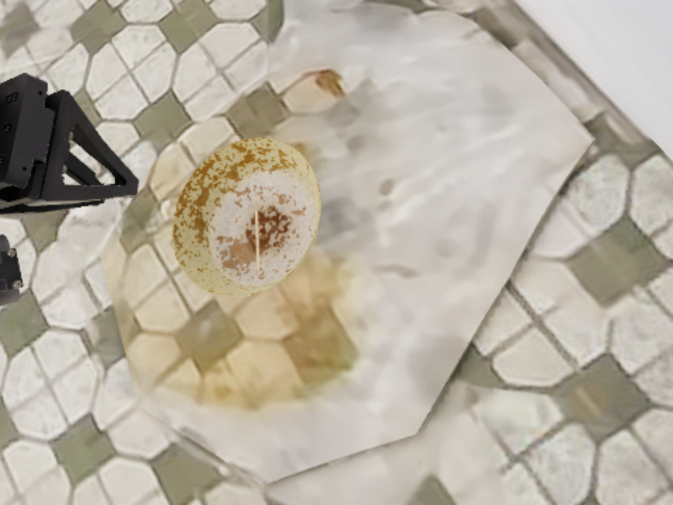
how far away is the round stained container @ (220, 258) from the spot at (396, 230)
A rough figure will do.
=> ~5 inches
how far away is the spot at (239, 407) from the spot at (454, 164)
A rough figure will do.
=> ~9 inches
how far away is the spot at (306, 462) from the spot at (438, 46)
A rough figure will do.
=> ~12 inches
